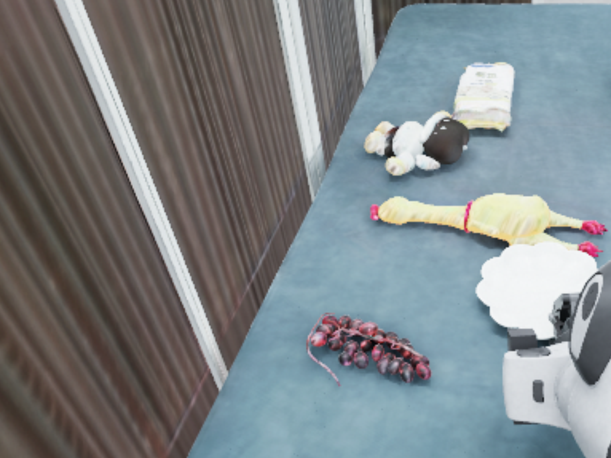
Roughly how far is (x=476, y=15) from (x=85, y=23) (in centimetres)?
102.8

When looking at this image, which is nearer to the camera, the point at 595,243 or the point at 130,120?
the point at 130,120

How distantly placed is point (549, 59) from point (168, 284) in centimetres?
87.8

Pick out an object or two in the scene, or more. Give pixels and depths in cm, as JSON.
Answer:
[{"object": "yellow rubber chicken", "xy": [524, 227], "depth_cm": 89.4}]

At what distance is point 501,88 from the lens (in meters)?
1.192

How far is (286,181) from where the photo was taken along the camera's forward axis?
1354 millimetres

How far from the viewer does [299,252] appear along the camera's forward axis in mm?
999

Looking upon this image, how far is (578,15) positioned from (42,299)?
4.147 ft

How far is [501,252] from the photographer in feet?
3.042

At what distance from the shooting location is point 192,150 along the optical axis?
997 mm

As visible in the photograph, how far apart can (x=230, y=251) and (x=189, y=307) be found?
18.8 cm

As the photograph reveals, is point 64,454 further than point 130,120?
No

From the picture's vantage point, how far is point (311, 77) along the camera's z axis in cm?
140.7

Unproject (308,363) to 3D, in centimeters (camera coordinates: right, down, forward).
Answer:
(0.5, 16.8, 83.7)

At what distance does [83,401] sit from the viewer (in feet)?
2.432

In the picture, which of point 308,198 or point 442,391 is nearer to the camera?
point 442,391

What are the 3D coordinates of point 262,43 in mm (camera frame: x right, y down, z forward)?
(-72, -321, 1199)

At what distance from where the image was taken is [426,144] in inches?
42.51
